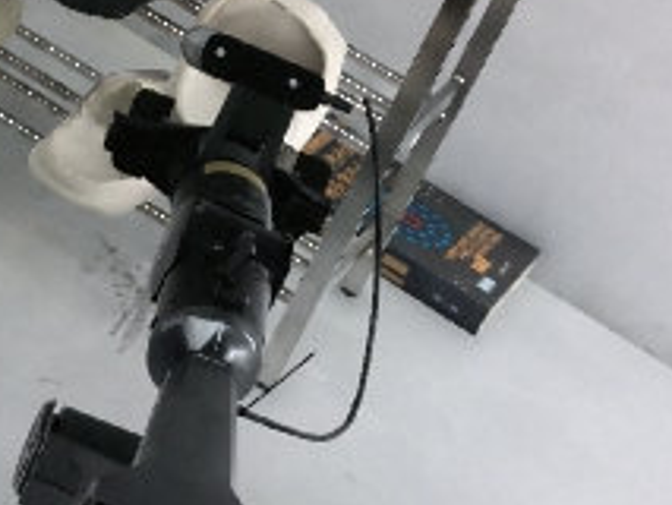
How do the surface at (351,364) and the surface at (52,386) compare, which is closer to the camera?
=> the surface at (52,386)
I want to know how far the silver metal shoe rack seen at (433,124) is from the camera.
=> 1.52 m
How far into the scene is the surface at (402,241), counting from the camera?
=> 1.66 m
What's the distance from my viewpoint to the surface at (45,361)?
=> 1.31 m
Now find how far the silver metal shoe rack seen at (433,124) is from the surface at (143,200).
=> 0.27 m
